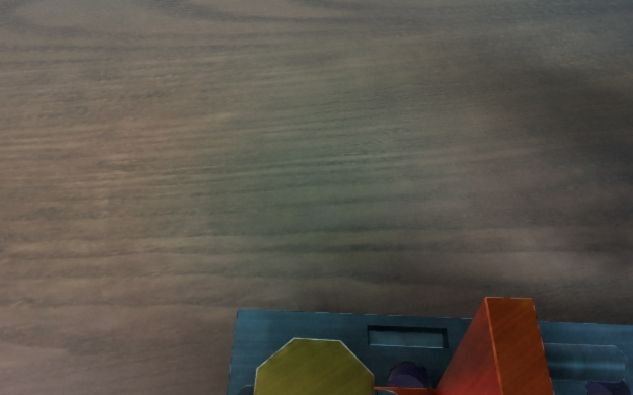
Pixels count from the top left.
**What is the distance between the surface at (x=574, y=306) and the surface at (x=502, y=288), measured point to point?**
Around 1.2 inches.

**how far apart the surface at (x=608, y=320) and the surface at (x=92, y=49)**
12.6 inches or so.

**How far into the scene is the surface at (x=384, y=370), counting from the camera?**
Depth: 5.5 inches.

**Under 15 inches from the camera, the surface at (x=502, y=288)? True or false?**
true

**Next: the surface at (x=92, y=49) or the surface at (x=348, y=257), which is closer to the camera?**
The surface at (x=348, y=257) is nearer the lens.

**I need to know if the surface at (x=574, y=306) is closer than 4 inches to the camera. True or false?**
false

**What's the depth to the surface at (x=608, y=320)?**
Around 9.7 inches.

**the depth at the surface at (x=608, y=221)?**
It's 11.0 inches away.

